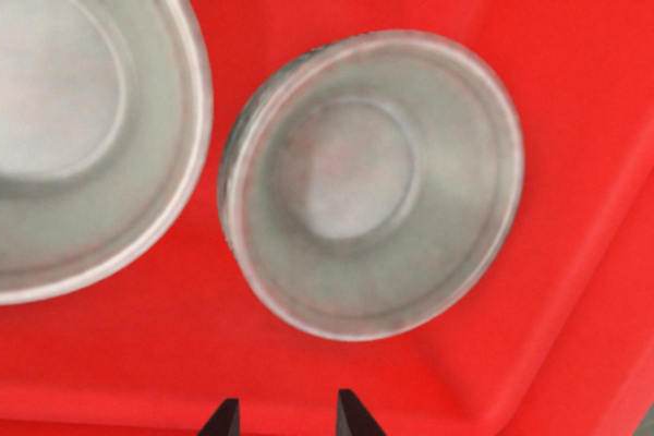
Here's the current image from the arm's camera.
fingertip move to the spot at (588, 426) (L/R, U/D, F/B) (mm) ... 129 right, 78 down, 70 forward
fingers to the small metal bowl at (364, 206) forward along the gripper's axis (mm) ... 169
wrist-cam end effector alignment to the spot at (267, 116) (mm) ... 9 left, 52 up
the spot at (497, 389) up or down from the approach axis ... down
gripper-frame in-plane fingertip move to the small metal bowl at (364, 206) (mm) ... 41 right, 11 down
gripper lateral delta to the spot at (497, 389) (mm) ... 101 right
